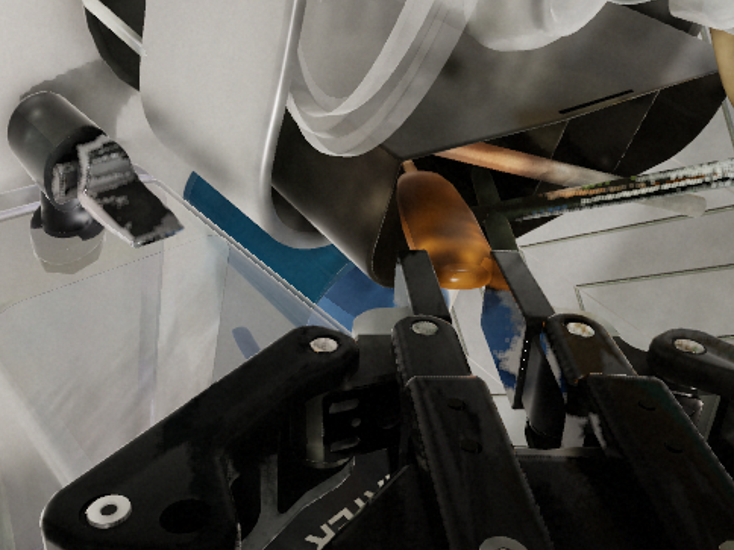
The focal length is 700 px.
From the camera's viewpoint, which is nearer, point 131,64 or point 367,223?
point 367,223

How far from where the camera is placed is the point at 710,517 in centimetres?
8.0

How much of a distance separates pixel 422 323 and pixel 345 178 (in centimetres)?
8.2

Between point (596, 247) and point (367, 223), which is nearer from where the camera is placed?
point (367, 223)

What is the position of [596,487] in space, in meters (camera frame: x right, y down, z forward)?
(0.030, 0.028, 0.093)

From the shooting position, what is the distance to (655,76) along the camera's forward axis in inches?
12.45

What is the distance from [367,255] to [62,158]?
5.27 inches

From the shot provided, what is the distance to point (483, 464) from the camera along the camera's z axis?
0.282 feet

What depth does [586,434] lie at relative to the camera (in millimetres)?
104

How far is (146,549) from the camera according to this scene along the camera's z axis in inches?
3.03

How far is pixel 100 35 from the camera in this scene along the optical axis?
0.869 feet

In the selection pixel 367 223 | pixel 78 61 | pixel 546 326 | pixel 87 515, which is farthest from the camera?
pixel 78 61

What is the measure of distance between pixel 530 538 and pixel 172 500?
41 mm

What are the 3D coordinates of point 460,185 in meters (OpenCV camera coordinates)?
(0.040, -0.038, 0.302)

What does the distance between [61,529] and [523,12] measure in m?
0.197

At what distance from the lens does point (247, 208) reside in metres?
0.220

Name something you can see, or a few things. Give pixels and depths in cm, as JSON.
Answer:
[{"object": "orange handled utensil", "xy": [422, 208], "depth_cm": 18.9}]

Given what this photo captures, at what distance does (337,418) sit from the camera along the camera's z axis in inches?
4.67
